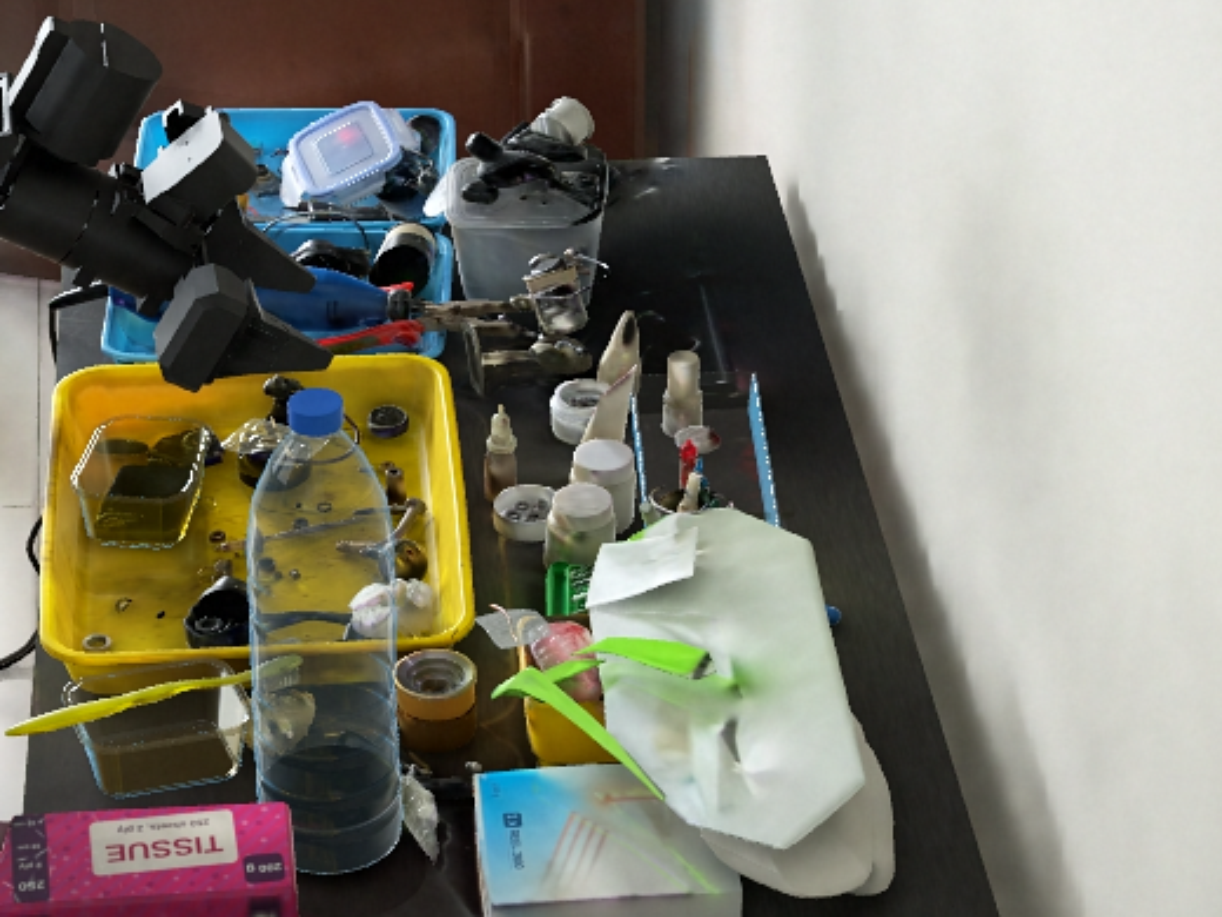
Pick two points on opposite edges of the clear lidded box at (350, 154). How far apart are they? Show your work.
Actual span ~ 11.3 cm
Endpoints: (279, 190), (406, 127)
Span in the image = sqrt((406 - 279)**2 + (190 - 127)**2) = 142 px
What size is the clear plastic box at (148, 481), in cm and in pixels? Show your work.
Actual span ~ 8.6 cm
Endpoints: (77, 466), (199, 492)
Span in the image = sqrt((199 - 77)**2 + (492 - 466)**2) = 125 px
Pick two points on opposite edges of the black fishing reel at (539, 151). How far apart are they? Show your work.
Actual span ~ 9.4 cm
Endpoints: (468, 151), (586, 151)
Span in the image = 586 - 468 = 118 px
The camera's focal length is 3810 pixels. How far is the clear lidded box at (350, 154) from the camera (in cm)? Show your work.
Distance from the camera = focal length * actual span / span in the image = 3810 * 11.3 / 142 = 303.2 cm
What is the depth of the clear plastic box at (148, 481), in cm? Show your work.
Distance from the camera = focal length * actual span / span in the image = 3810 * 8.6 / 125 = 262.1 cm
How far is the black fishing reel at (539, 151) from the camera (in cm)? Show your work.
Distance from the camera = focal length * actual span / span in the image = 3810 * 9.4 / 118 = 303.5 cm
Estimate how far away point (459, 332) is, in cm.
279.9
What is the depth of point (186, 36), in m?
3.628
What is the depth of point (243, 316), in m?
2.071
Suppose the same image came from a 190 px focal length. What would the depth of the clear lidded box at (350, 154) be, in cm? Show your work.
Distance from the camera = focal length * actual span / span in the image = 190 * 11.3 / 142 = 15.1 cm
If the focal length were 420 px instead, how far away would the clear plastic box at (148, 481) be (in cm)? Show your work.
Distance from the camera = focal length * actual span / span in the image = 420 * 8.6 / 125 = 28.9 cm
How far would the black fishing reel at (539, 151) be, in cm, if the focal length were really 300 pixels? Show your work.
Distance from the camera = focal length * actual span / span in the image = 300 * 9.4 / 118 = 23.9 cm
